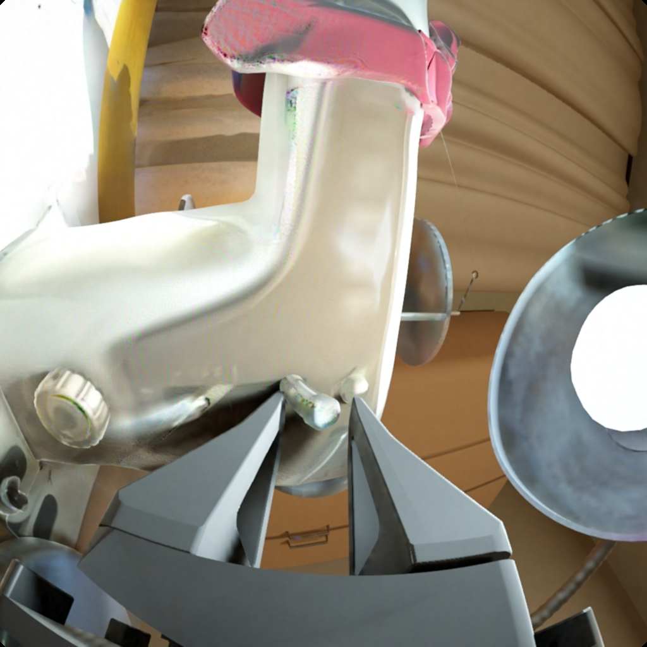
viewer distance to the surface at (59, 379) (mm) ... 79
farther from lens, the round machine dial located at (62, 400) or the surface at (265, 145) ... surface at (265, 145)
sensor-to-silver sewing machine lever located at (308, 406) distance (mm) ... 97
